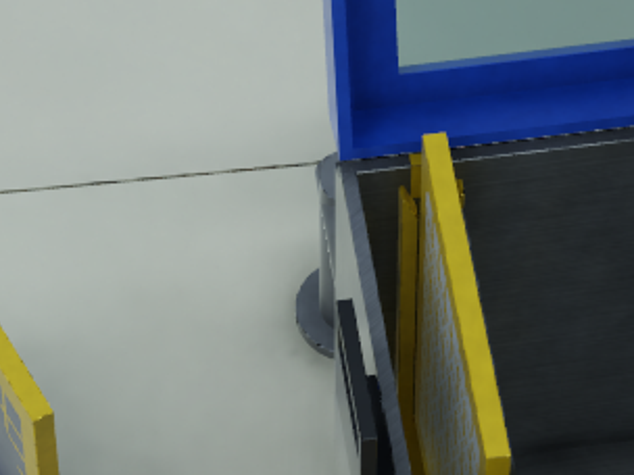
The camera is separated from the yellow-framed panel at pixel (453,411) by 3.8ft.
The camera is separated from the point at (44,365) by 4.3ft.
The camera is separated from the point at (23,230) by 4.4ft.
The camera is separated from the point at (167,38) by 4.6ft.
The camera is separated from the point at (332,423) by 4.3ft.
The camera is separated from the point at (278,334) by 4.4ft.
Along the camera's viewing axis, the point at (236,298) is 4.4ft out.
